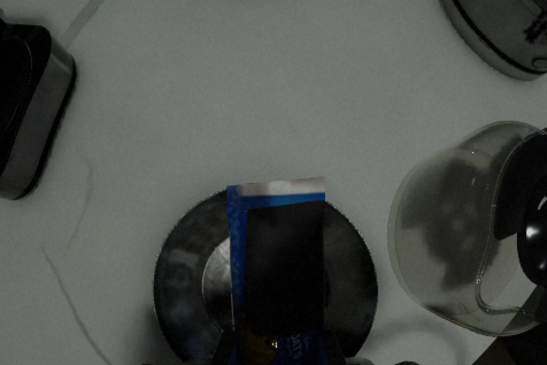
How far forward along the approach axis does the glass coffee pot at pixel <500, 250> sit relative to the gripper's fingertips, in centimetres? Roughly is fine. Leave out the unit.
4

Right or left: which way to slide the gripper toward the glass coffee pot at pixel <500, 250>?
right

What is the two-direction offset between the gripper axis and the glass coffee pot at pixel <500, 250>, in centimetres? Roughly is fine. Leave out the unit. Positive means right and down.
[17, -3]

